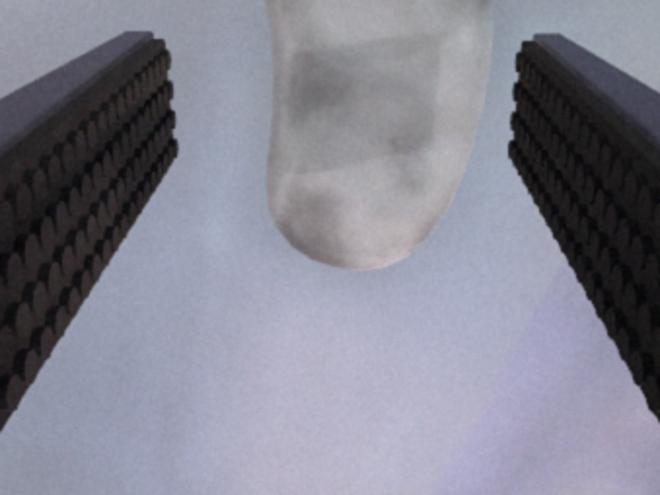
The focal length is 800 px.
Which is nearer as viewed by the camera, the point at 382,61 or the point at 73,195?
the point at 73,195

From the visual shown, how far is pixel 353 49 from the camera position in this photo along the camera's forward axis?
0.460 feet

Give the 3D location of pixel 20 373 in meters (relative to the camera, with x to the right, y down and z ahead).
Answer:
(-0.027, 0.011, 0.071)

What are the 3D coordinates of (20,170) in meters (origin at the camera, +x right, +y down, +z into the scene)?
(-0.028, -0.007, 0.072)

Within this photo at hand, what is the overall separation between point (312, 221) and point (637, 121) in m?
0.086

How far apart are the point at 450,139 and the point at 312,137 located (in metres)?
0.027

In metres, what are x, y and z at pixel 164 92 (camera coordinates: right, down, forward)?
(-0.025, -0.024, 0.121)

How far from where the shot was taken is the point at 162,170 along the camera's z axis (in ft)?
0.397

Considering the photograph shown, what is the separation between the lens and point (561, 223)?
0.098 meters

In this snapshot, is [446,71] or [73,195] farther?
[446,71]

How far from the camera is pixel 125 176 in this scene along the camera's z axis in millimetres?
101

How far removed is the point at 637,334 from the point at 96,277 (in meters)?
0.057

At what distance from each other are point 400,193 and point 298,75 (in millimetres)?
31

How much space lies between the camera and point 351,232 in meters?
0.158

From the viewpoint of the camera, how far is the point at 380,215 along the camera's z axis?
0.513ft

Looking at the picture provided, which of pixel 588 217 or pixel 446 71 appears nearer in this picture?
pixel 588 217

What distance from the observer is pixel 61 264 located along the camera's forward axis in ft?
0.262

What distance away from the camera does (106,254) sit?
9.4 cm

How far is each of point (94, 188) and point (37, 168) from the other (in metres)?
0.016

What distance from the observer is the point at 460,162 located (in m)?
0.155
